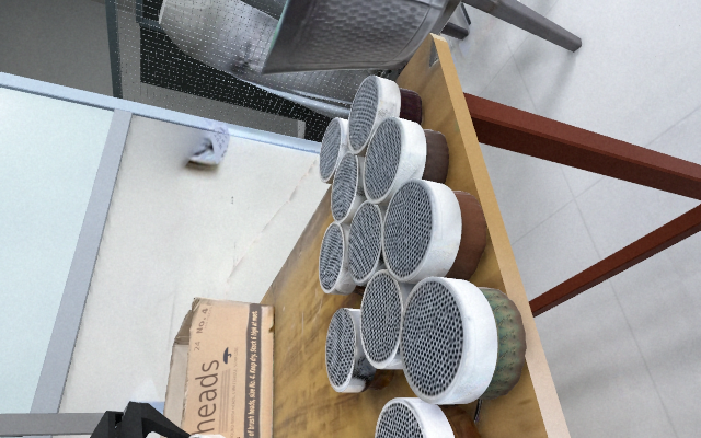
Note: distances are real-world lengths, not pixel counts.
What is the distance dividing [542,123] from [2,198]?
148.5 centimetres

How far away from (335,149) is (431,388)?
0.335 meters

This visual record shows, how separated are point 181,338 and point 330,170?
0.707m

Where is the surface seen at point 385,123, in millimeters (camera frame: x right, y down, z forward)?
(33, -93, 436)

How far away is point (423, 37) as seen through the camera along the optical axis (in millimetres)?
1330

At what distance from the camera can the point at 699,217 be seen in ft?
2.479

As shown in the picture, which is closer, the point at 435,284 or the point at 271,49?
the point at 435,284

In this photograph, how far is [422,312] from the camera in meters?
0.326

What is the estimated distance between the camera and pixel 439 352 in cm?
29.9

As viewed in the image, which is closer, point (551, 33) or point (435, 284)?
point (435, 284)

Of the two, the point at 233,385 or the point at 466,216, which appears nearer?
the point at 466,216

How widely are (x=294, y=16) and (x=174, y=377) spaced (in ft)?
2.932

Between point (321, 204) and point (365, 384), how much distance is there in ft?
1.216

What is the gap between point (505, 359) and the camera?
29.0 cm

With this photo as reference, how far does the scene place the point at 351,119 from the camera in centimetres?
52.3

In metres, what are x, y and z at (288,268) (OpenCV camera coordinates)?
(-0.121, 0.098, 0.884)

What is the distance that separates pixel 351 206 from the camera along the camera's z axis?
487 mm

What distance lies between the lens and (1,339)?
1.157 m

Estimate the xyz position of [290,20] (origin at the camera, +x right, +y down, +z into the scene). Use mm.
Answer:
(-144, -479, 1088)

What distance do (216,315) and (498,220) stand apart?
66.3cm

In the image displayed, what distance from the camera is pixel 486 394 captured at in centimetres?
30.3

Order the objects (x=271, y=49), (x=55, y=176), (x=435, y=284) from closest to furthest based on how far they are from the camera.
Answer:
(x=435, y=284)
(x=271, y=49)
(x=55, y=176)

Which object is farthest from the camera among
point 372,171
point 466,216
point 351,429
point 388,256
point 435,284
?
point 351,429
